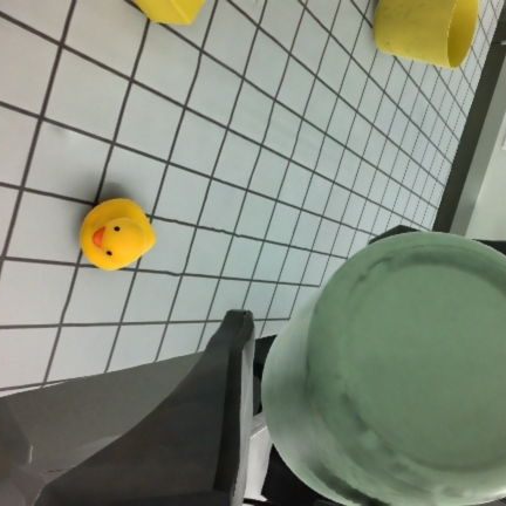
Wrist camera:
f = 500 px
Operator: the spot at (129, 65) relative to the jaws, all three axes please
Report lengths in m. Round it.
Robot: 0.12 to the left; 0.05 up; 0.22 forward
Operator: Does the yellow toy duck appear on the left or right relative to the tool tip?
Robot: left
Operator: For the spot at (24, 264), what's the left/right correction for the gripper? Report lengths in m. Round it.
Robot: 0.17 to the left
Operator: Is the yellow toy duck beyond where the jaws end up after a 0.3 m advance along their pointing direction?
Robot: nope
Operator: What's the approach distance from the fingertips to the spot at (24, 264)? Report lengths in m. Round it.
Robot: 0.15
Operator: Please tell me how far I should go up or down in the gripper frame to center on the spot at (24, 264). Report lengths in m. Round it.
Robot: 0.05 down
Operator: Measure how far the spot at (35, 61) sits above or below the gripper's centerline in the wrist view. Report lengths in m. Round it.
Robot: 0.05 up
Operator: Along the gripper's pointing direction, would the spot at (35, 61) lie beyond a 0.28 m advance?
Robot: nope
